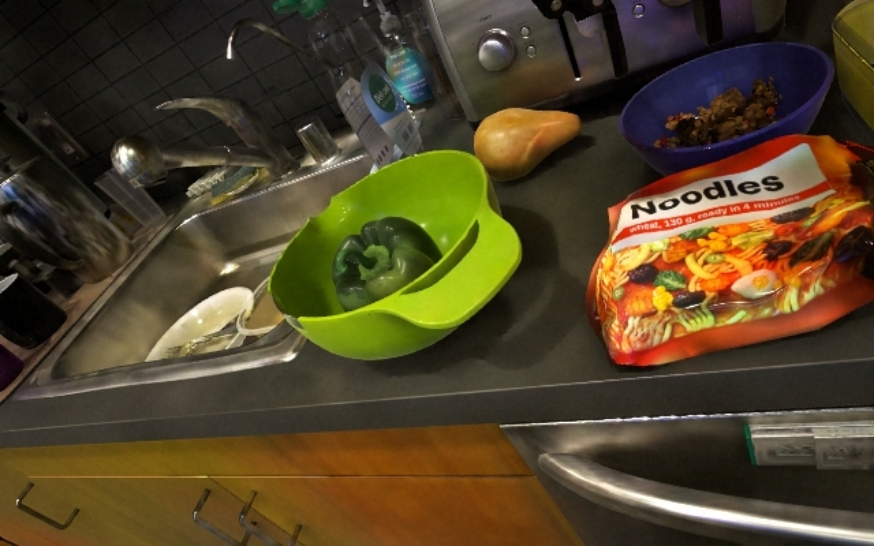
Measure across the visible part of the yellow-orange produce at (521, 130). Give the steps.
Actual span ≈ 6.0 cm
Opposite edges: (505, 109), (543, 159)
Span in the image = √((543 − 505)² + (159 − 109)²) = 63 px
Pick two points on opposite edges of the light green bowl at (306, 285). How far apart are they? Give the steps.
Actual span ≈ 16.2 cm
Opposite edges: (292, 324), (498, 201)
Span in the image = √((498 − 292)² + (324 − 201)²) = 240 px
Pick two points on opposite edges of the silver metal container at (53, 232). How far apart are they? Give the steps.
Actual span ≈ 13.9 cm
Opposite edges: (30, 256), (88, 198)
Span in the image = √((88 − 30)² + (256 − 198)²) = 82 px
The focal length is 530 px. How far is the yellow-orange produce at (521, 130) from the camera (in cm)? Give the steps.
Depth = focal length × actual span ÷ span in the image = 530 × 6.0 ÷ 63 = 50.5 cm
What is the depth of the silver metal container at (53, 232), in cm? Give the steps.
Depth = focal length × actual span ÷ span in the image = 530 × 13.9 ÷ 82 = 89.8 cm
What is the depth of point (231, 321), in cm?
86.2
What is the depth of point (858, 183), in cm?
28.2
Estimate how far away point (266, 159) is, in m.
0.858
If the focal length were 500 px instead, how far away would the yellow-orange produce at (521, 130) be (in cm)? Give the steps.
Depth = focal length × actual span ÷ span in the image = 500 × 6.0 ÷ 63 = 47.6 cm
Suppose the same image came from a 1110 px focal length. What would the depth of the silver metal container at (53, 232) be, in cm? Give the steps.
Depth = focal length × actual span ÷ span in the image = 1110 × 13.9 ÷ 82 = 188.2 cm
